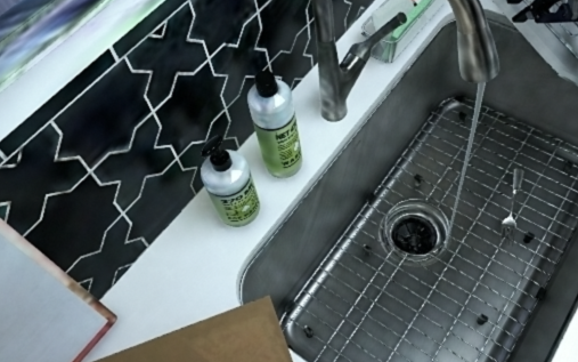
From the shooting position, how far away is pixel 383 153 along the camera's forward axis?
3.552 ft

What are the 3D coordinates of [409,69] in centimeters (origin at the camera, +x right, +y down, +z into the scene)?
(22.2, -20.5, 100.0)

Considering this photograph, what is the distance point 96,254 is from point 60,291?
0.265 feet

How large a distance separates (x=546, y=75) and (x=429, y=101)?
9.27 inches

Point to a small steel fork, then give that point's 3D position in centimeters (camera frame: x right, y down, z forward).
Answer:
(509,224), at (41.5, 8.2, 102.3)

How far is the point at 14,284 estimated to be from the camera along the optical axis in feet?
2.027

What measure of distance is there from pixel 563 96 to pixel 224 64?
686 millimetres

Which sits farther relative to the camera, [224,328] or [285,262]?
[285,262]

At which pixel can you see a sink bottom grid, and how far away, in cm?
(457, 98), 119.6 cm

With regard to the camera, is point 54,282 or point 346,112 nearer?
point 54,282

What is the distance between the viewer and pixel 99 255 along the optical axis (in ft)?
2.475

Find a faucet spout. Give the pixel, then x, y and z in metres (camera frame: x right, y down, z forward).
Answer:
(477, 32), at (0.207, -0.163, 0.595)

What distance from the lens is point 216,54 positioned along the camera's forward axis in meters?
0.748

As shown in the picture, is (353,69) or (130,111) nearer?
(130,111)

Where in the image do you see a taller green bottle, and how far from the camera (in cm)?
(279, 129), 76.8 cm

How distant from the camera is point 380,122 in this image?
39.26 inches

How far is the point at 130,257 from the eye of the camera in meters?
0.816

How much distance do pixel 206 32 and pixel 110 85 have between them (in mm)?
155

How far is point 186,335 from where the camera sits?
0.505m

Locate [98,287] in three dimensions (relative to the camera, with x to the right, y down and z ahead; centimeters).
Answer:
(-26.8, 14.9, 78.7)

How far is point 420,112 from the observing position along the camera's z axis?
3.782ft
